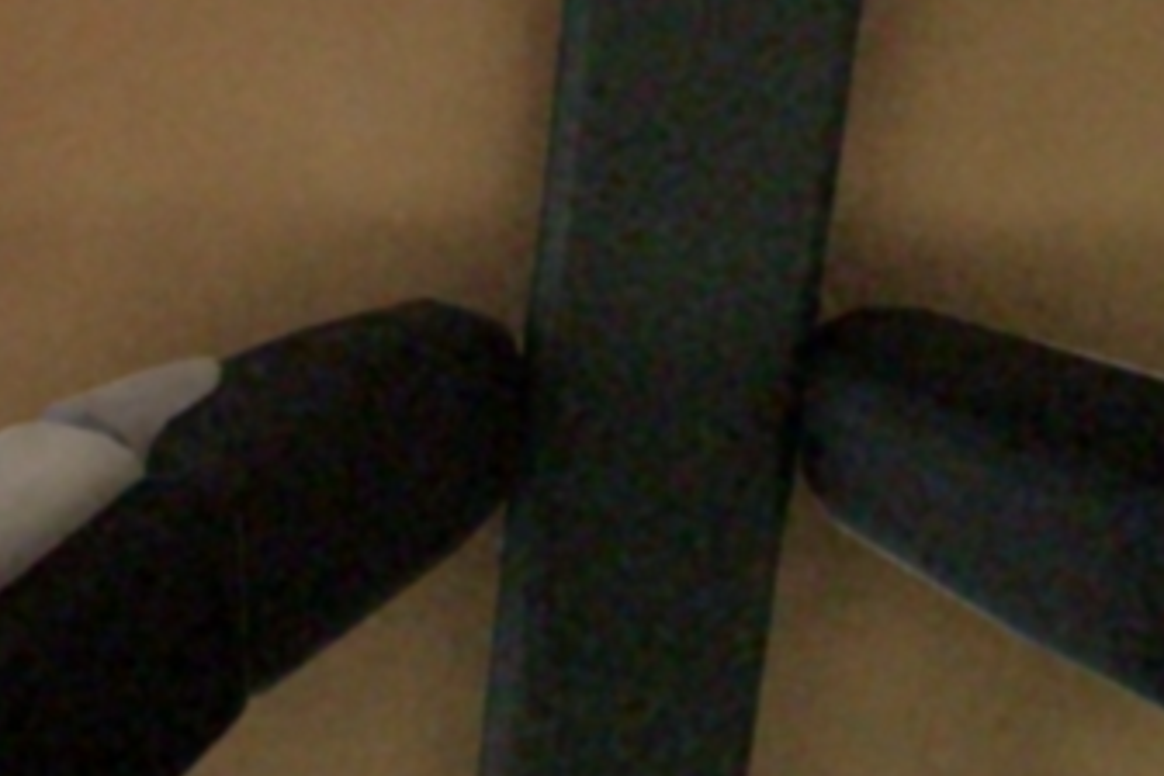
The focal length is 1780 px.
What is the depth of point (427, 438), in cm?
11.2
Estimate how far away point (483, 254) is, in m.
0.14
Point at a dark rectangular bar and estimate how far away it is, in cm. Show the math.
Pixel: (639, 438)
Endpoints: (530, 267), (820, 305)
Size in pixels = √((820 - 530)² + (305 - 267)²) = 292 px
Real size ≈ 2.0 cm
Depth = focal length × real size / size in pixels = 1780 × 2.0 / 292 = 12.2 cm
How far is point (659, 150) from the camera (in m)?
0.12
